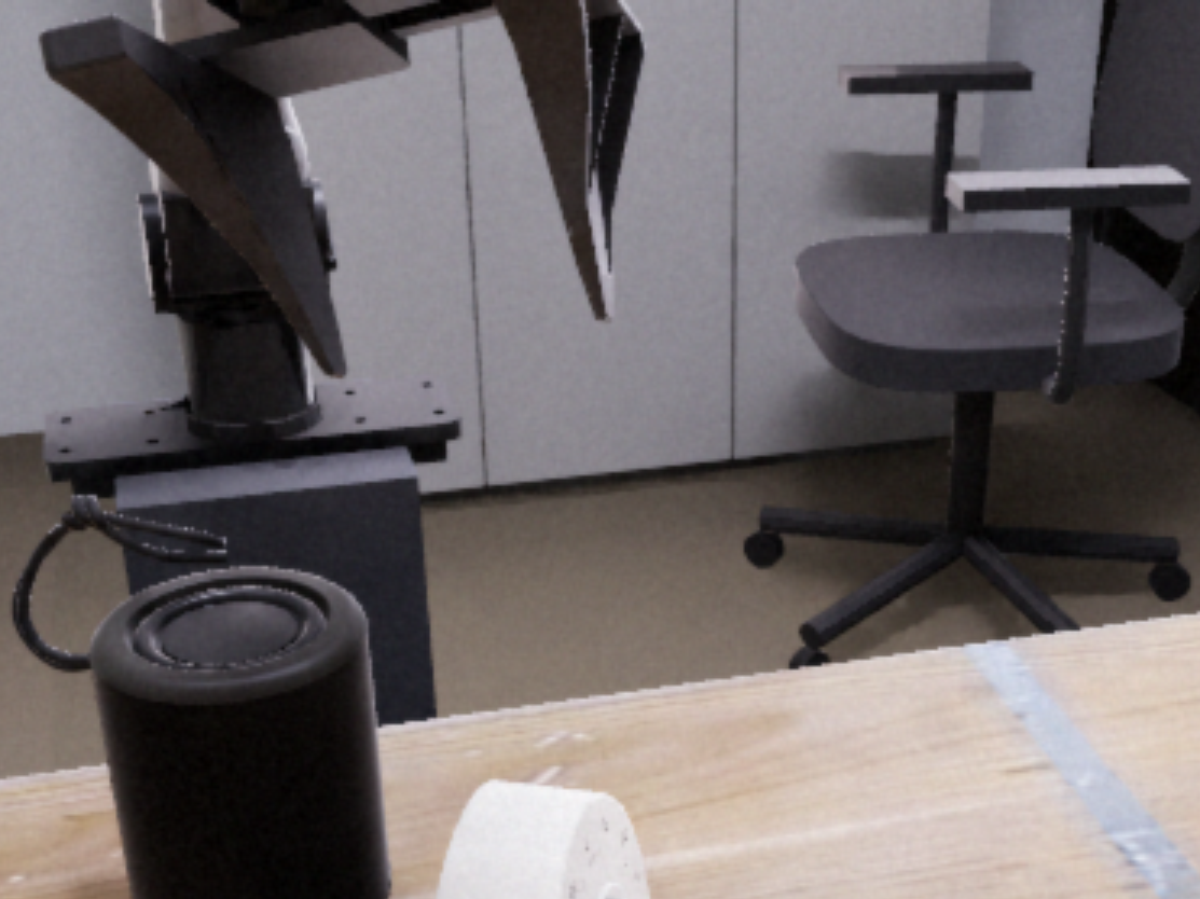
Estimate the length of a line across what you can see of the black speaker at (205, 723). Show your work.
Real size ~ 8.1 cm
Opposite edges: (107, 764), (368, 657)
Apparent size = sqrt((368 - 107)**2 + (764 - 657)**2) = 282 px
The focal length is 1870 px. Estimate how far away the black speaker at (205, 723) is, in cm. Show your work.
Depth = focal length * real size / apparent size = 1870 * 8.1 / 282 = 53.7 cm
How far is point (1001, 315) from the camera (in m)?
2.321
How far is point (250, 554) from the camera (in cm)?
89.8
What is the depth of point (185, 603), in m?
0.568
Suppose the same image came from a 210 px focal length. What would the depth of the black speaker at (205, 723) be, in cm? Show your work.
Depth = focal length * real size / apparent size = 210 * 8.1 / 282 = 6.0 cm
